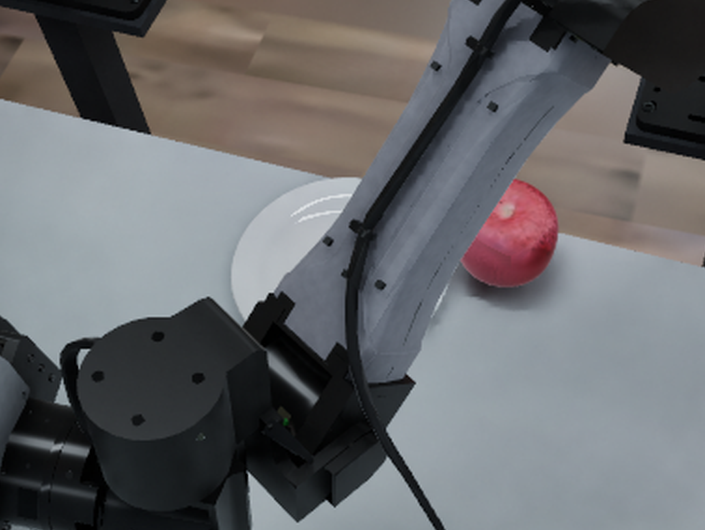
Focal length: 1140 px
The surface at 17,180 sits 89.6cm from the camera.
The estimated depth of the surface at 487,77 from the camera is 47.6cm.
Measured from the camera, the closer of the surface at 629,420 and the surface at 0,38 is the surface at 629,420.
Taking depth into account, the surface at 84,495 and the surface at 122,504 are 1.7cm apart.
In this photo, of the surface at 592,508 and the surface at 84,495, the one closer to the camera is the surface at 84,495.
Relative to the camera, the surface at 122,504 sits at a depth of 49.7cm.
